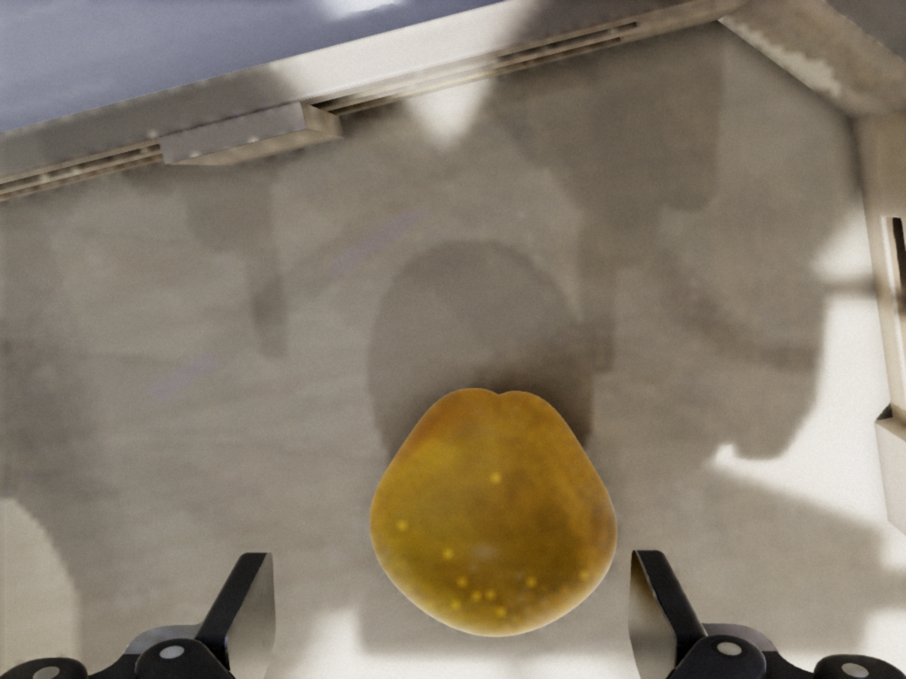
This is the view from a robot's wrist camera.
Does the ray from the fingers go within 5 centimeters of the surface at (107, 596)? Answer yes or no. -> No.
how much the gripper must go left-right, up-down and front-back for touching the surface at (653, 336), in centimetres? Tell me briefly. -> You'd move 5.5 centimeters to the right, 4.9 centimeters up and 3.7 centimeters forward.
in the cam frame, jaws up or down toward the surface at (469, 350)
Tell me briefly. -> Up, in its own frame.
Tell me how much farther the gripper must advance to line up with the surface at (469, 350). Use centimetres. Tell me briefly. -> 3.8 centimeters forward.
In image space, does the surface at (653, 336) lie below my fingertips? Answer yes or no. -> No.
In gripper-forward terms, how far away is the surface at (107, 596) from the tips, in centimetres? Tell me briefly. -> 4.1 centimeters from the fingertips.
